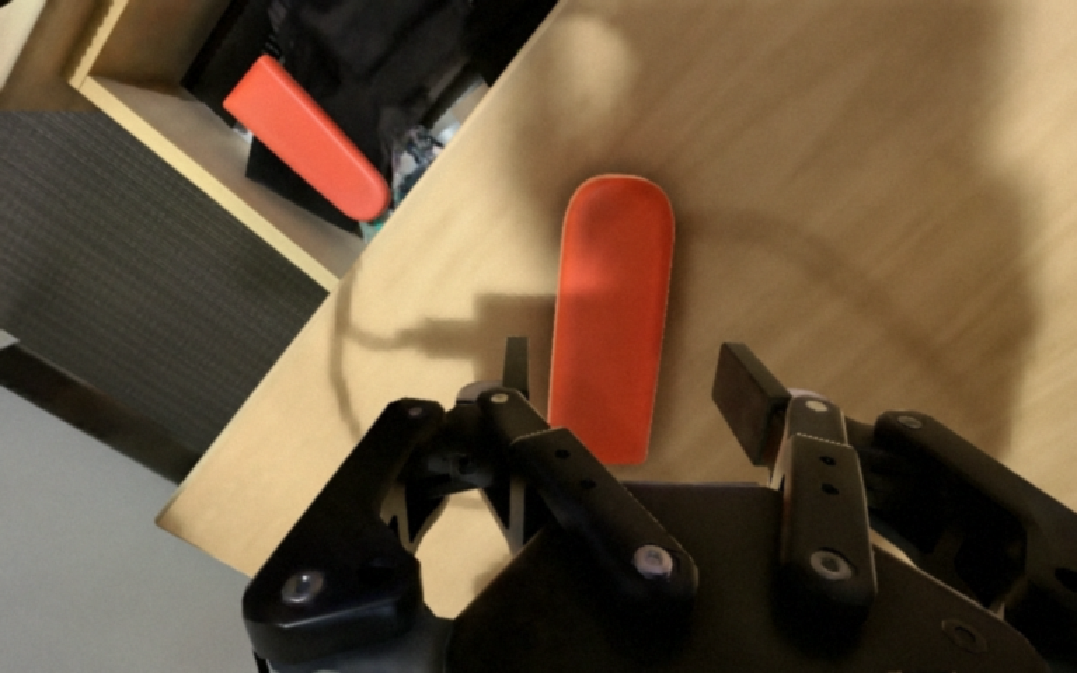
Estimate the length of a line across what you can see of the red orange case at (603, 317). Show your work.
True size ~ 4.1 cm
Opposite edges: (555, 313), (664, 324)
Size in the image = sqrt((664 - 555)**2 + (324 - 313)**2) = 110 px
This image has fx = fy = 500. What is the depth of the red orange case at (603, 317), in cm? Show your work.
Distance = focal length * true size / size in the image = 500 * 4.1 / 110 = 18.6 cm
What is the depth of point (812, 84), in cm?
17.6
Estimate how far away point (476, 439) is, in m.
0.115
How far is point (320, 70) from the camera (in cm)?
32.0
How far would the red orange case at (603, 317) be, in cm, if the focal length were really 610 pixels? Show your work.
Distance = focal length * true size / size in the image = 610 * 4.1 / 110 = 22.7 cm
